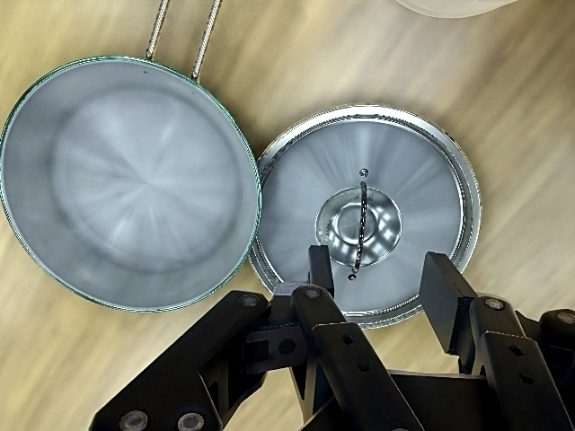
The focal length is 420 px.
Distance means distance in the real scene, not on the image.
1. How far is the spot at pixel x=370, y=70 from the spot at pixel x=305, y=217? Round it.
I get 8 cm.
2. Answer this for the image: the spot at pixel x=462, y=54 closer to the camera than the spot at pixel x=217, y=226? (yes/no)
Yes
3. Looking at this photo, what's the depth of the spot at pixel x=305, y=217? Round it.
21 cm or so.
4. If you measured straight from the spot at pixel x=30, y=12 to the spot at pixel x=572, y=96 with a ruler, what would you get? Round it.
The distance is about 26 cm.
5. Is the spot at pixel x=30, y=12 less than 14 cm away from where the picture was taken? (yes/no)
No
